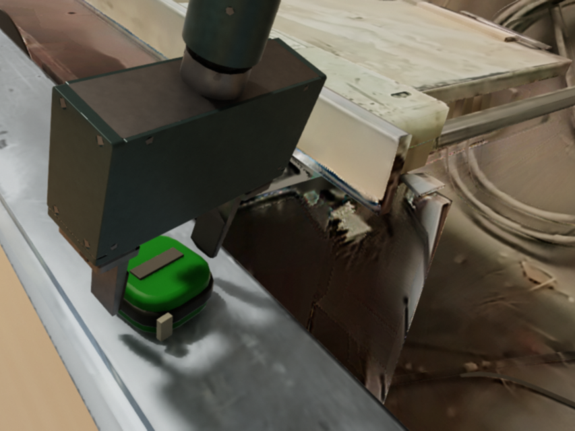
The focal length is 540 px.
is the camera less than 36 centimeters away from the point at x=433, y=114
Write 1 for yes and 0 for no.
0
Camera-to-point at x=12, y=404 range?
about 31.2 centimeters
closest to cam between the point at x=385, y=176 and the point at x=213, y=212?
the point at x=213, y=212
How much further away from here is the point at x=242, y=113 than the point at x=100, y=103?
about 4.3 centimeters
